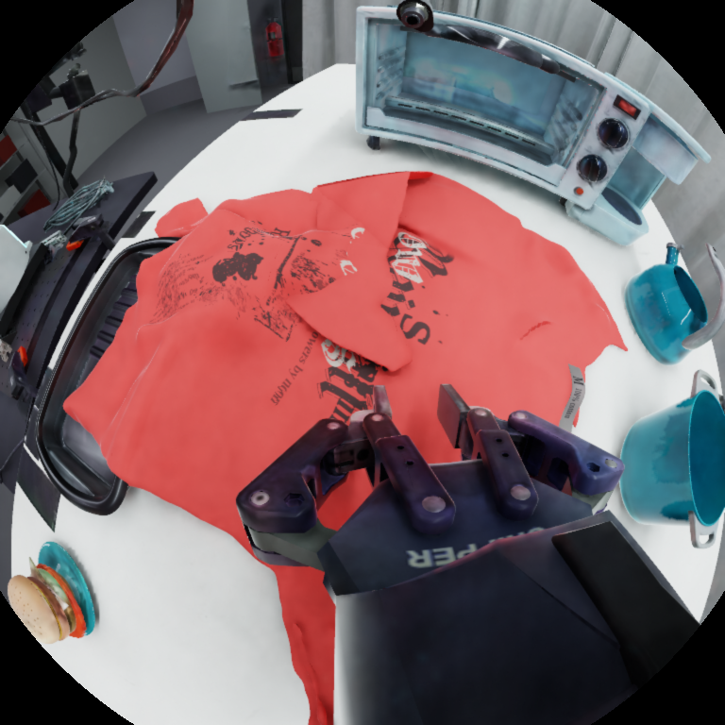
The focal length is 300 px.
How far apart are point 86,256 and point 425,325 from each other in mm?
510

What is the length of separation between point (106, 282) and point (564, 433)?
1.238ft

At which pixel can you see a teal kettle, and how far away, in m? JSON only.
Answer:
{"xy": [661, 306], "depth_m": 0.194}

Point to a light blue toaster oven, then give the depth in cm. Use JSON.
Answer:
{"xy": [490, 98], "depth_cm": 20.1}

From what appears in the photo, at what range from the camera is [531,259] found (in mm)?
250

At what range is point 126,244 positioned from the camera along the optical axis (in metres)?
0.27

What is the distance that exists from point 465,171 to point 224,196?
0.31 metres

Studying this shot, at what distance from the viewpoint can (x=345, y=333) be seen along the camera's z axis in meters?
0.21

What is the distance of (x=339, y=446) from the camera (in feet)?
0.37

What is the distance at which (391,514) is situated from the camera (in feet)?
0.24

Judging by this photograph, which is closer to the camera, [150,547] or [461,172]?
[150,547]

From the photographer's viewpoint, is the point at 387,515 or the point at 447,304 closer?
the point at 387,515

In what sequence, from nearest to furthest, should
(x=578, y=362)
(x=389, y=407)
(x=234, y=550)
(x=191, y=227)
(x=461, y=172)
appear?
(x=389, y=407), (x=234, y=550), (x=578, y=362), (x=191, y=227), (x=461, y=172)

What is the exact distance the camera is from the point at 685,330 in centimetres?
17.5

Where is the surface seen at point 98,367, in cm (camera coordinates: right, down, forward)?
(-24.1, 0.5, 19.4)

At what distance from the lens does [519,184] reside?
12.54 inches

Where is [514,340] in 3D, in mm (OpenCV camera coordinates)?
(117, -17, 206)

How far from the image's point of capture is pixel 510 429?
0.12 metres

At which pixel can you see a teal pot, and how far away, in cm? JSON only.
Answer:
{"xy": [679, 439], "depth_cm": 11.9}

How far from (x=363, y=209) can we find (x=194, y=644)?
400 millimetres
